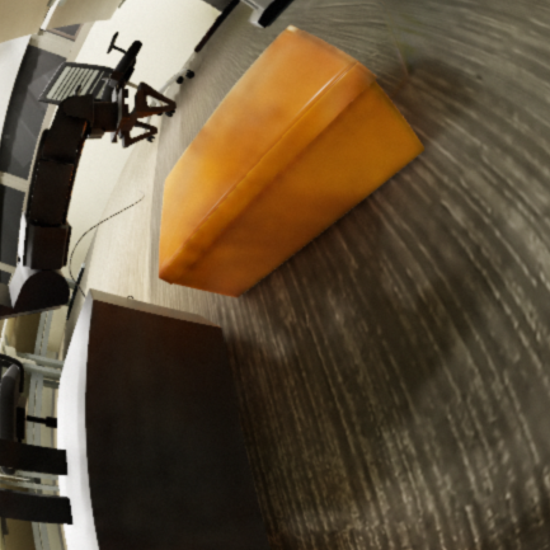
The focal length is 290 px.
estimated 3D distance, the point at x=299, y=314 to the orange box at x=338, y=161 (centimeters):
21.5
nearer the camera, the point at x=353, y=24 or the orange box at x=338, y=161:
orange box at x=338, y=161
Euclidean the point at x=496, y=215–the point at x=275, y=482 (centimeters):
44.3
the point at x=263, y=47/the point at x=456, y=169 farther from lens:
point at x=263, y=47
the point at x=299, y=314 z-depth (centimeters):
41.2
the point at x=546, y=215 observed depth (centimeters):
19.4
the point at x=275, y=482 observed depth (centimeters):
34.9
real distance the point at x=263, y=47 to the point at x=456, y=169 (centimeters):
91.7
